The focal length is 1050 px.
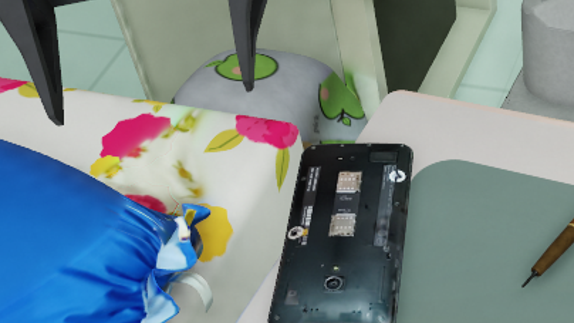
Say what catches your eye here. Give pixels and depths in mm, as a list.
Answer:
- black disassembled smartphone (360, 226): 615 mm

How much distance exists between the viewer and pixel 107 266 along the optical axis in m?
0.671

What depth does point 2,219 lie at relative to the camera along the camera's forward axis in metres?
0.705

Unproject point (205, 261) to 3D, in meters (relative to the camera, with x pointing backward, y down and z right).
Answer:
(-0.840, 0.079, -0.065)

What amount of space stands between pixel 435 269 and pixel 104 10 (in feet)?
4.436

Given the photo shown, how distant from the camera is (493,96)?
59.26 inches

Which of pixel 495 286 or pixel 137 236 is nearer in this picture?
pixel 495 286

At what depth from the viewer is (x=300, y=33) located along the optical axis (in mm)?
1247

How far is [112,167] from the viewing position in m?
0.933

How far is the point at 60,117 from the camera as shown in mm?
508

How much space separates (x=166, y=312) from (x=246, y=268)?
8.52 inches

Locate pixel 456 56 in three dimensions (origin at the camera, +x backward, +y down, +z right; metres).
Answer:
(-1.552, -0.156, 0.252)

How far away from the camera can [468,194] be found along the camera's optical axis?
0.629m

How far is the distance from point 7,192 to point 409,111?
27.9cm

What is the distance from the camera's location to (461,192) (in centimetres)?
63.1

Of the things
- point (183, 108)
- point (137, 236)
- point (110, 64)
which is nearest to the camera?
point (137, 236)

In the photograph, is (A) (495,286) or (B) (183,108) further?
(B) (183,108)

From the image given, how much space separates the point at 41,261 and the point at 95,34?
3.824 ft
